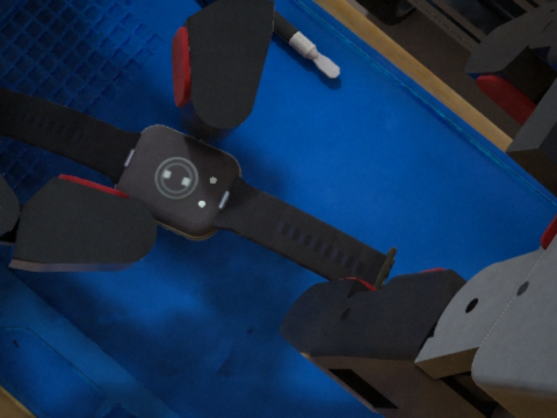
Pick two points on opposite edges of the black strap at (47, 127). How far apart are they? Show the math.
True size: about 2.0 cm
Endpoints: (40, 148), (56, 103)
Size in pixels = sqrt((56 - 40)^2 + (148 - 103)^2) = 48 px
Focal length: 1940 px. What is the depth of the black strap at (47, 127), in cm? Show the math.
Distance from the camera = focal length * true size / size in pixels = 1940 * 2.0 / 48 = 80.8 cm
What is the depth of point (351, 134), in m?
0.876
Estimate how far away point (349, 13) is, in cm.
89.4
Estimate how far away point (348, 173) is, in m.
0.871
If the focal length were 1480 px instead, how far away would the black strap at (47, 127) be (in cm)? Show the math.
Distance from the camera = focal length * true size / size in pixels = 1480 * 2.0 / 48 = 61.7 cm
